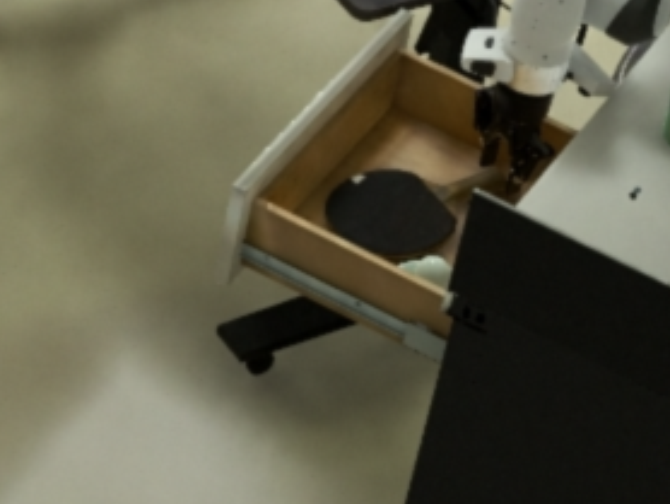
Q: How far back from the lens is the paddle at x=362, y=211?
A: 4.36 m
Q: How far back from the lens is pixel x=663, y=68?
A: 4.43 m
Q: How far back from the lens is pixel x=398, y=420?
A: 5.13 m
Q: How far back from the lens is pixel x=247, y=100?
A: 5.63 m
